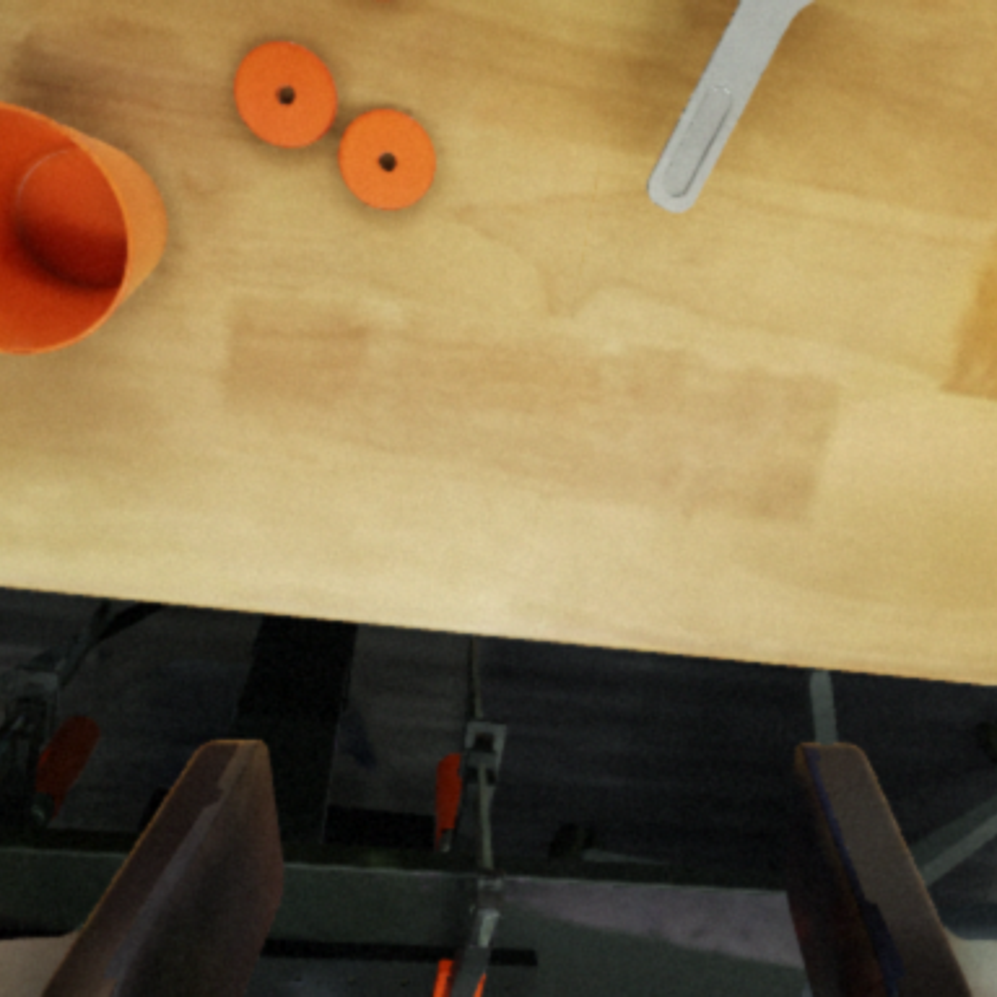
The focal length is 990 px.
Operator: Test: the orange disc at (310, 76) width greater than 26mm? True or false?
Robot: True.
